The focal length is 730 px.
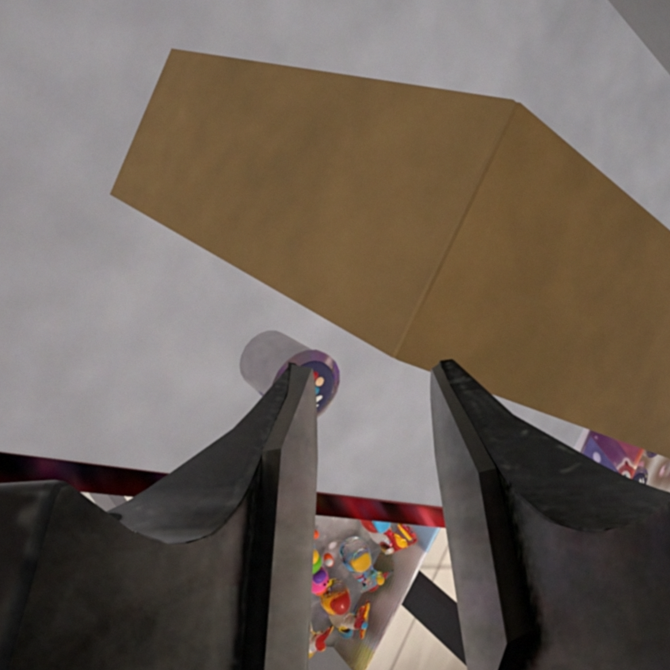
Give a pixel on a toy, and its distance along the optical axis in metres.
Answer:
(363, 571), 0.937 metres

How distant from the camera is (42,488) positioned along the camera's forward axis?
0.115 ft

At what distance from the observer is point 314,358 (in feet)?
1.434

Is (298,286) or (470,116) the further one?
(298,286)

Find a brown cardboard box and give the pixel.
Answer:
(500, 247)

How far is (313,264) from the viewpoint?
24.7 cm

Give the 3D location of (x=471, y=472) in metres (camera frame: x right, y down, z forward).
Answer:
(0.018, 0.018, 0.095)

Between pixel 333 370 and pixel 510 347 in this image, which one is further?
pixel 333 370

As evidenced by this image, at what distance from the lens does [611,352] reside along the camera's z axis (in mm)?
276

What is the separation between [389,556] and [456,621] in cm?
13.5

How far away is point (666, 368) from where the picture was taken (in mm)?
305

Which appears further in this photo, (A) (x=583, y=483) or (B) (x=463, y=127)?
(B) (x=463, y=127)

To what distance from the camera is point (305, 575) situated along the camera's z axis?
0.123 meters

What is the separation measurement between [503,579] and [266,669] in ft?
0.092

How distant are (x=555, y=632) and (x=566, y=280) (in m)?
0.191

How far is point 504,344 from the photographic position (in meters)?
0.237

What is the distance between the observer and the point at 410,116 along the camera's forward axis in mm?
232

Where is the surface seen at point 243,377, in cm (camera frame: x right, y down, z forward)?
(-5.9, 2.7, 47.1)

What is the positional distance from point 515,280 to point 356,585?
818 millimetres
